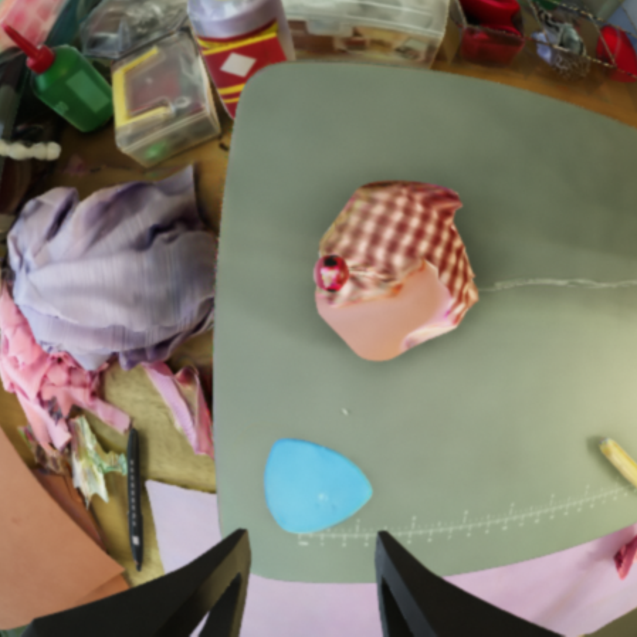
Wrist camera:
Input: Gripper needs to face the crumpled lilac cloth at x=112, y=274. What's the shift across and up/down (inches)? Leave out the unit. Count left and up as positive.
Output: [5, 3]
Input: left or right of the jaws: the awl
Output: right
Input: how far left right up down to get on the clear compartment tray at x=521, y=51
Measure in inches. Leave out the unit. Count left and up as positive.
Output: [-6, 10]
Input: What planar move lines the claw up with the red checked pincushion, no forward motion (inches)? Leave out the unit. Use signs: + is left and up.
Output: [-1, 3]
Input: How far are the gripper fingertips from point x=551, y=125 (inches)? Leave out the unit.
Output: 9
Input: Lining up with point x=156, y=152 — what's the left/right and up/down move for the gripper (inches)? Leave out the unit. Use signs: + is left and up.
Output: [5, 7]
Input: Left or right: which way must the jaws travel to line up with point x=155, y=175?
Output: left
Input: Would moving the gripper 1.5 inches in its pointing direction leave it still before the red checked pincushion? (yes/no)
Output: No
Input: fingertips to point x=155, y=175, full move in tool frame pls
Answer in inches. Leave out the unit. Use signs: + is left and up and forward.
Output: [5, 6, 6]
